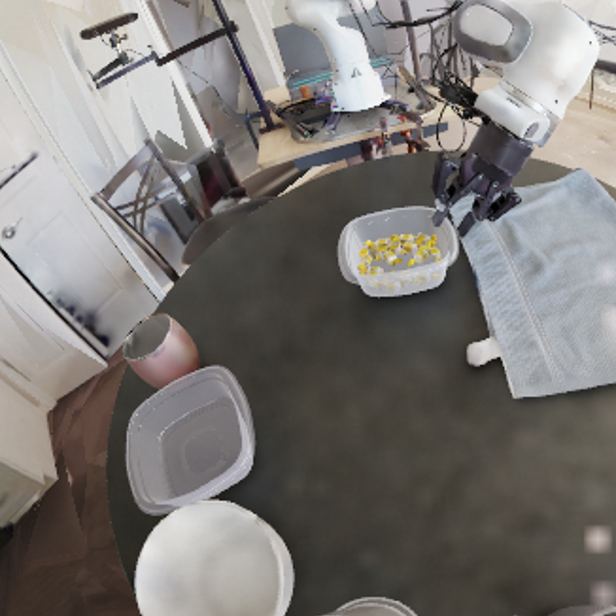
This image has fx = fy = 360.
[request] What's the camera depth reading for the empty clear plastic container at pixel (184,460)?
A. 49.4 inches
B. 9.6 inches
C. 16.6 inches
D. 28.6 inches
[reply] C.
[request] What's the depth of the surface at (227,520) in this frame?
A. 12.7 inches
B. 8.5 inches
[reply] A.
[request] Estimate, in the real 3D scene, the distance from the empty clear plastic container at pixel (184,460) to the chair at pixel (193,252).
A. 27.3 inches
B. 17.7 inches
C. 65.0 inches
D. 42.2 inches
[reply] D.
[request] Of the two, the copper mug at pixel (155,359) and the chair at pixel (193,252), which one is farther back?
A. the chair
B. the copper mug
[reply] A.
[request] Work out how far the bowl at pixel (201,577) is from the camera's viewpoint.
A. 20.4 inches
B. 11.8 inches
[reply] B.
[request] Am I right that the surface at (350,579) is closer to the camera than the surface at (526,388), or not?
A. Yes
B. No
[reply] A.
